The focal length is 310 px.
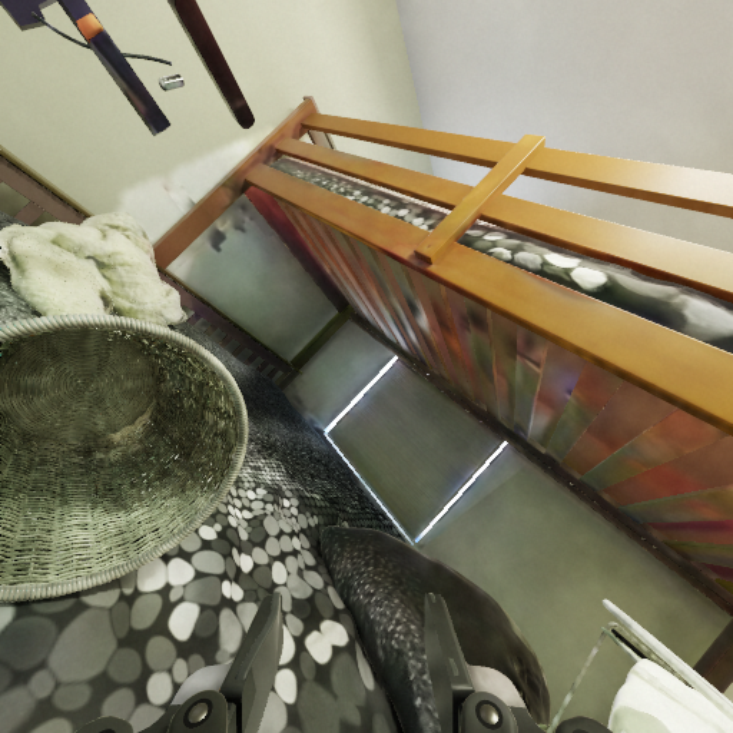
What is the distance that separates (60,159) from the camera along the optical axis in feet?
3.353

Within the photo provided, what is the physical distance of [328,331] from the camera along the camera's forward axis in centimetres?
201.0

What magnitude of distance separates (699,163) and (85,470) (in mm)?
1849

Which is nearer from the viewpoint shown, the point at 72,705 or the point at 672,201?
the point at 72,705

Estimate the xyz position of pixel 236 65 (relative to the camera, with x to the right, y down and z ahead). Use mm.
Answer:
(-486, -1129, 1162)

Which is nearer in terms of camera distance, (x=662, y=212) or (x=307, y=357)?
(x=662, y=212)

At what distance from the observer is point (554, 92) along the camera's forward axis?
1198mm

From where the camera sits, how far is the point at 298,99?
1344 millimetres

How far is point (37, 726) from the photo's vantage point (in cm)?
23.1

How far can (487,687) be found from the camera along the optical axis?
82 mm

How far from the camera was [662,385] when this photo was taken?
16.48 inches

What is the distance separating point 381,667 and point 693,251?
0.844 metres

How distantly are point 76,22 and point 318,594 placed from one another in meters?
0.974

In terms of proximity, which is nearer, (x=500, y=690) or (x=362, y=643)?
(x=500, y=690)

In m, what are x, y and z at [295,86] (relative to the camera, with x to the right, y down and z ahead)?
(-0.300, -1.184, 1.312)

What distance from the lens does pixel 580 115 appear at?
1.194 metres

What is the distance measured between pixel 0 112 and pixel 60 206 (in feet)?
0.879
